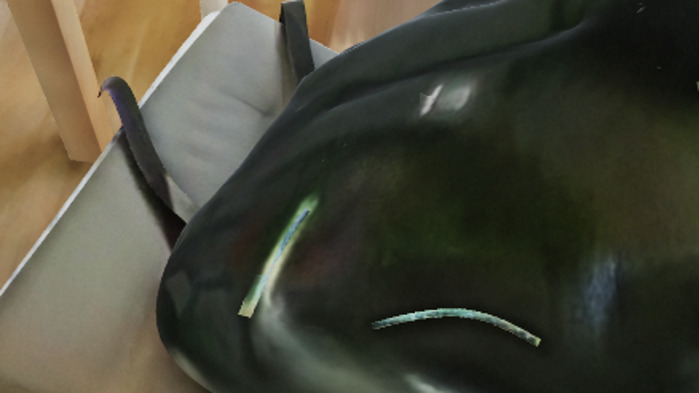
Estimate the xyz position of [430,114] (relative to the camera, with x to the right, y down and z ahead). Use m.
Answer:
(0.048, -0.050, 0.460)

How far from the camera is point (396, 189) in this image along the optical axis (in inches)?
17.37

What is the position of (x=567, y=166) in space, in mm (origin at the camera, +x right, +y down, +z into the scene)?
(107, -15, 377)

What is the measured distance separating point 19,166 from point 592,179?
103.2cm

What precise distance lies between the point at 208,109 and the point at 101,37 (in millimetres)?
699

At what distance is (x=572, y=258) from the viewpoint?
1.205 feet

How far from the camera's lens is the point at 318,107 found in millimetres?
578

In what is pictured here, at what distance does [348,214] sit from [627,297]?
0.168 metres

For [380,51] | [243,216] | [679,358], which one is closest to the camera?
[679,358]

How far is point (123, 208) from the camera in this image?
655 mm

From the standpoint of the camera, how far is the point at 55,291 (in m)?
0.611

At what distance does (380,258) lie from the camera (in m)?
0.434

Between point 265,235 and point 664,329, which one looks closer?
point 664,329

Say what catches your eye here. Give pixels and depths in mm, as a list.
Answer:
- black backpack (596, 130): 371 mm

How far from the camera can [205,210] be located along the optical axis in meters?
0.575

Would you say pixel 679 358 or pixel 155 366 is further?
pixel 155 366

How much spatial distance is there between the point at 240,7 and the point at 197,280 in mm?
358

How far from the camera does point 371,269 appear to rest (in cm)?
43.6
